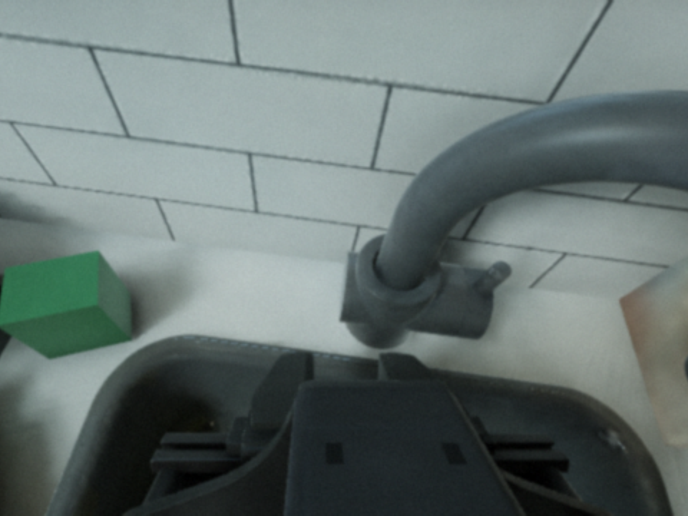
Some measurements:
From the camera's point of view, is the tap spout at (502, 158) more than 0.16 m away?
No.
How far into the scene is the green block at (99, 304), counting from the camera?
0.154 m.
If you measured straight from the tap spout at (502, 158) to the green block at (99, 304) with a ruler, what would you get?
0.152 m.
